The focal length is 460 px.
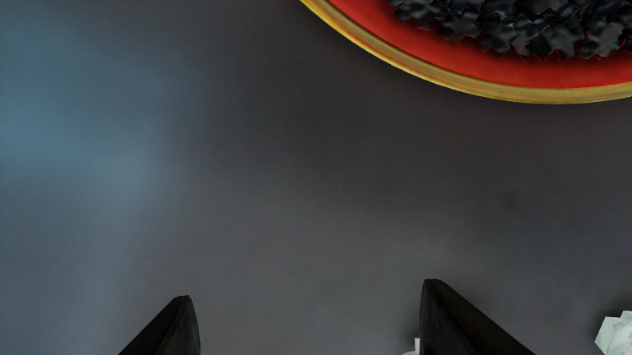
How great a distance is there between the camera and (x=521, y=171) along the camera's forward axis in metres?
0.167

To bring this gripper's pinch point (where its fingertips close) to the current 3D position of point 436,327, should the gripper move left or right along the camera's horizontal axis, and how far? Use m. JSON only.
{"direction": "right", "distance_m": 0.024}

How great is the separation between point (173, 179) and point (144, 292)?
0.159 ft

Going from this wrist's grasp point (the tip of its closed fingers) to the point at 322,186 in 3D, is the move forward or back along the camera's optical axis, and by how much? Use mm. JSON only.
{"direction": "forward", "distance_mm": 66}

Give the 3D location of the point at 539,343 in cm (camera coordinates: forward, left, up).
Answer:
(19.8, -9.7, -7.2)

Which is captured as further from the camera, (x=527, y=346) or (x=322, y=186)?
(x=527, y=346)

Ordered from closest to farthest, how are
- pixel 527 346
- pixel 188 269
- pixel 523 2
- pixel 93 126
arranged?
1. pixel 523 2
2. pixel 93 126
3. pixel 188 269
4. pixel 527 346

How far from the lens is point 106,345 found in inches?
7.18

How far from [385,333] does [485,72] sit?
0.376ft

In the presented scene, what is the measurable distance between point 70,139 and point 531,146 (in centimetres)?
15.9

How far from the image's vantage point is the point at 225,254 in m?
0.171

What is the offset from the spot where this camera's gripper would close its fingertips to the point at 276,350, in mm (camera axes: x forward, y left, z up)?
(91, 14, -43)

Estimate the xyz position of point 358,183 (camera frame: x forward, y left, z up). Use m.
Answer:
(0.164, -0.015, -0.002)

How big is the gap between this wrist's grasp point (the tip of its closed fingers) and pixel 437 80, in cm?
7.1

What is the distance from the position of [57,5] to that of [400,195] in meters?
0.127

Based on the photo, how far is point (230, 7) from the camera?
0.459 ft

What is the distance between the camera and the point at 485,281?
18.4cm

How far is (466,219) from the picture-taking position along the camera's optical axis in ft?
0.568

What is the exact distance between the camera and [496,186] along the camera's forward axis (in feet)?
0.554

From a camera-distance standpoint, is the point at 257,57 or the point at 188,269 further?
the point at 188,269

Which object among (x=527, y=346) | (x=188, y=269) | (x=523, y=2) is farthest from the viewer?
(x=527, y=346)

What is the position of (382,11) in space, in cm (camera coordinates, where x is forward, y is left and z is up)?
(13.0, -1.9, 4.7)

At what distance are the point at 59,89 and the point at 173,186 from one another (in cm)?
4.7

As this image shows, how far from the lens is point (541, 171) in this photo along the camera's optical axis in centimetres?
16.8

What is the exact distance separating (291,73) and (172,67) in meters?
0.038

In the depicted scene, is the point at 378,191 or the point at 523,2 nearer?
the point at 523,2

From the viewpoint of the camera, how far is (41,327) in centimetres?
17.7
